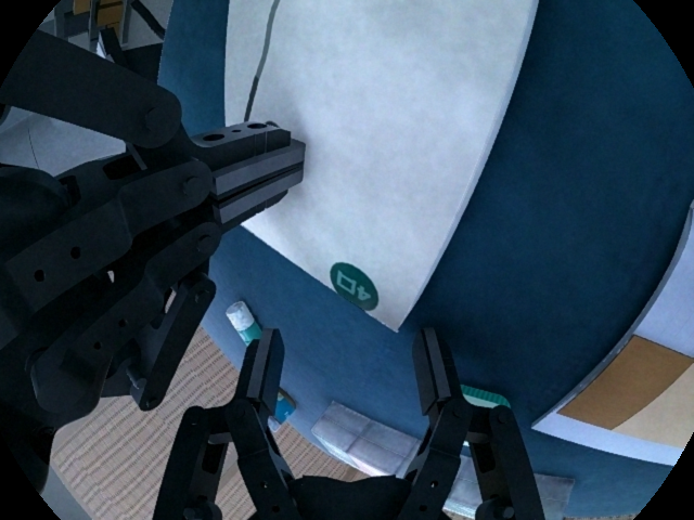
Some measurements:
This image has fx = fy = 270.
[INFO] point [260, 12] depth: 62 millimetres
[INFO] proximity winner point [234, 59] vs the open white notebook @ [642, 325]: The open white notebook @ [642, 325]
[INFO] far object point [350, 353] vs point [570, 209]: Point [350, 353]
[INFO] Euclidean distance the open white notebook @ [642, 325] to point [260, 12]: 177 millimetres
